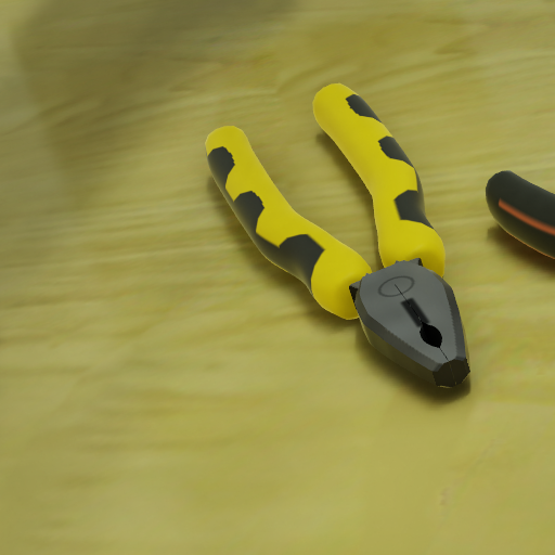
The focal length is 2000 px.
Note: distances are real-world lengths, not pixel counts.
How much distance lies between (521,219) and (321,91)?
12.3 cm

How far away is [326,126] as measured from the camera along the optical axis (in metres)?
0.625

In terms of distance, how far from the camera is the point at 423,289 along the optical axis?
51.4 cm

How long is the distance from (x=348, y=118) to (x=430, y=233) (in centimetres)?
8.3

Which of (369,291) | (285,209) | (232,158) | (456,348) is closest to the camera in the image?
(456,348)

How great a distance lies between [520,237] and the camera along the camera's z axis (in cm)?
53.6

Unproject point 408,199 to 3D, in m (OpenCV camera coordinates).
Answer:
(0.036, -0.021, 0.555)

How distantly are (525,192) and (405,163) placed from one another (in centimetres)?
5.1

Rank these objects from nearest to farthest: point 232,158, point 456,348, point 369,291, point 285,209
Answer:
point 456,348 < point 369,291 < point 285,209 < point 232,158

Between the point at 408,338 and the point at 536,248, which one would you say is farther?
the point at 536,248

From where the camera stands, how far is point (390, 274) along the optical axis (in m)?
0.526

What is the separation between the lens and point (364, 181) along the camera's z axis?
58.8 cm

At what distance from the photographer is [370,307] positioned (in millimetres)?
515

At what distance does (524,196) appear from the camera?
1.752 ft

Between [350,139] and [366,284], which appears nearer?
[366,284]

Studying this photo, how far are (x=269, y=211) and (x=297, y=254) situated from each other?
26 mm

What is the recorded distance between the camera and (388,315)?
508mm

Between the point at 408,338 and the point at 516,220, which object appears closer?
the point at 408,338

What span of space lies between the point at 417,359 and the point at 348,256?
0.185 feet

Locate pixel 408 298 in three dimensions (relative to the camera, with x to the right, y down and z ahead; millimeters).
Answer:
(33, 5, 513)

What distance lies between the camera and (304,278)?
54.6cm

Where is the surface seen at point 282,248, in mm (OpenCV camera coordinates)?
(1, -8, 559)

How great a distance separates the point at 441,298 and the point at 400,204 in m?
0.053
